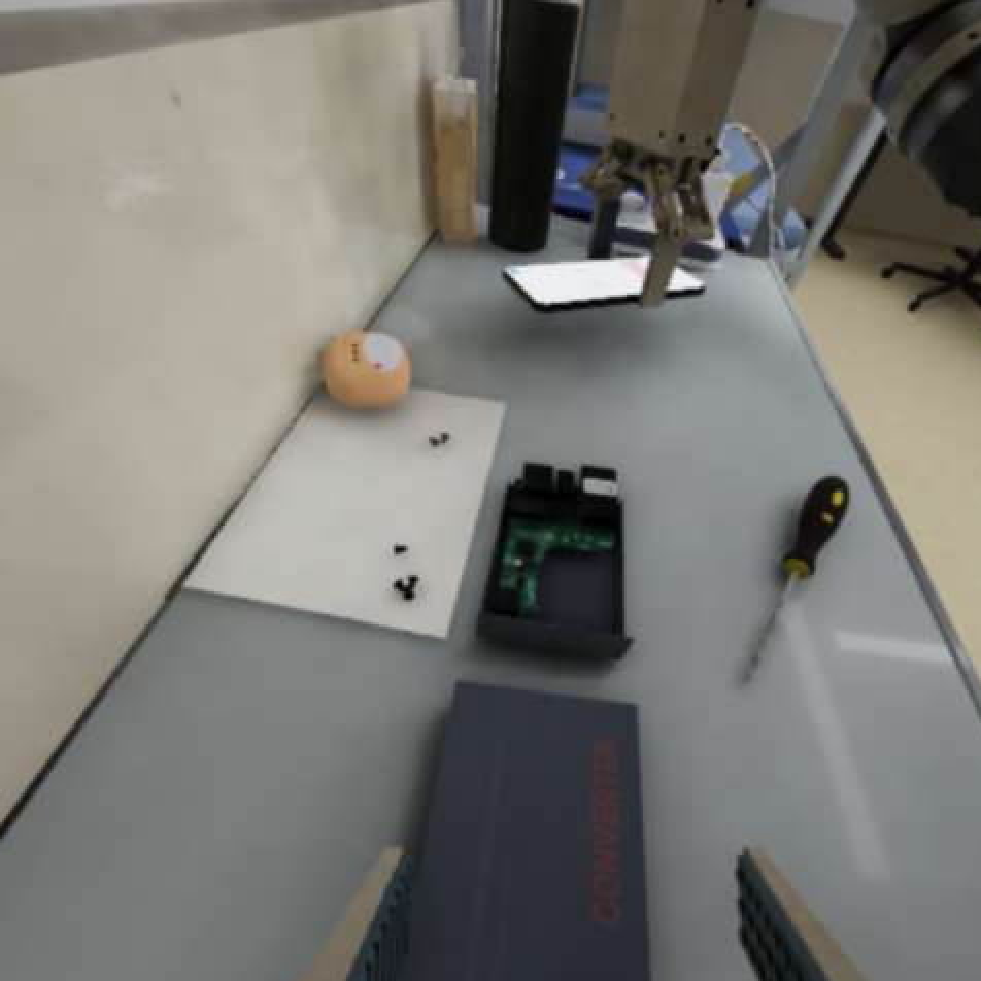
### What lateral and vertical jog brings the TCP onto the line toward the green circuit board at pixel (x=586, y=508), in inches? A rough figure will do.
right: 1 inch, then up: 4 inches

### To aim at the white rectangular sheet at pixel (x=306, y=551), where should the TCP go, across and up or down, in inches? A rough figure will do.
left: 5 inches, then up: 3 inches

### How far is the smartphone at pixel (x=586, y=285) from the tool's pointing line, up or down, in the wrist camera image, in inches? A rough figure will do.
up: 11 inches

